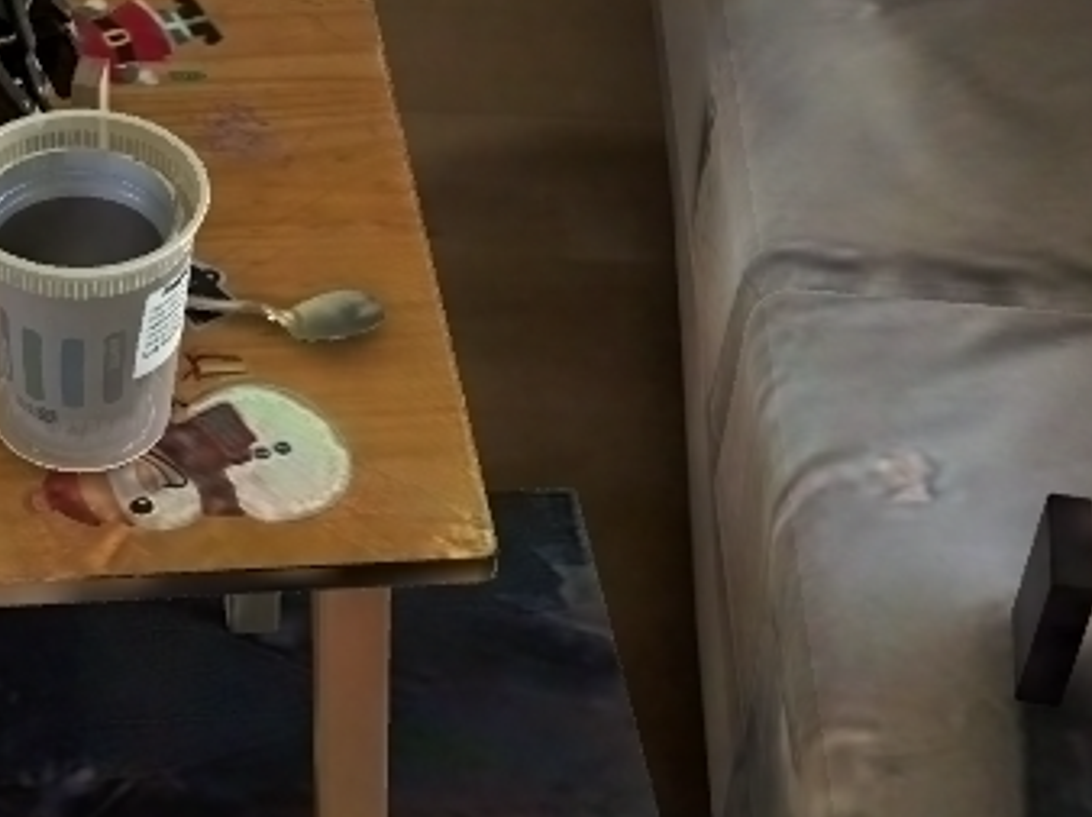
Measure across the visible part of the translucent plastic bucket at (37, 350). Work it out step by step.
True size ≈ 16.7 cm
Edges: (63, 110), (130, 461)
Size in the image = √((130 - 63)² + (461 - 110)²) = 357 px
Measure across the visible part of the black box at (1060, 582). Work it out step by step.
True size ≈ 14.7 cm
Edges: (1025, 700), (1086, 497)
Size in the image = √((1086 - 1025)² + (700 - 497)²) = 212 px
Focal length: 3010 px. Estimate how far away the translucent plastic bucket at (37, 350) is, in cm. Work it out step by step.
Depth = focal length × true size / size in the image = 3010 × 16.7 / 357 = 140.8 cm
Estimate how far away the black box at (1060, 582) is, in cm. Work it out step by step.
Depth = focal length × true size / size in the image = 3010 × 14.7 / 212 = 208.7 cm
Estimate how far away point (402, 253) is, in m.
1.54
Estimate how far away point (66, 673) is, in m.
2.04
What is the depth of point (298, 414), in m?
1.45
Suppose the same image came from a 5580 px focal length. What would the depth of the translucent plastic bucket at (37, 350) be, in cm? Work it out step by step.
Depth = focal length × true size / size in the image = 5580 × 16.7 / 357 = 261.0 cm
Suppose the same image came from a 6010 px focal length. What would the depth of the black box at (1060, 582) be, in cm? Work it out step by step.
Depth = focal length × true size / size in the image = 6010 × 14.7 / 212 = 416.7 cm
